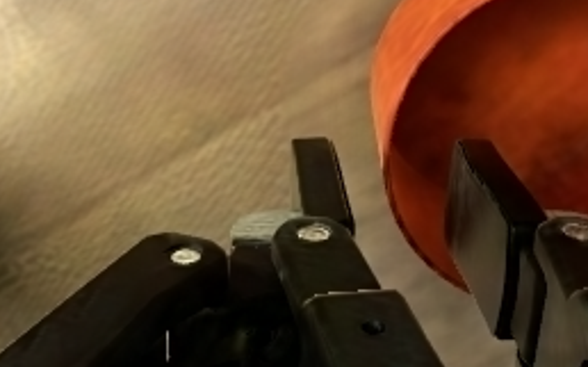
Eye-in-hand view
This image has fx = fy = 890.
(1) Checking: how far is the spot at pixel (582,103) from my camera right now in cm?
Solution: approximately 22.4 centimeters
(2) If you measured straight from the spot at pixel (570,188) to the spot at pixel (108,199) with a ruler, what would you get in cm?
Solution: approximately 11.8 centimeters
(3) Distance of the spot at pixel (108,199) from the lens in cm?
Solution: approximately 23.1 centimeters
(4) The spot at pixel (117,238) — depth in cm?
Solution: approximately 23.5 centimeters
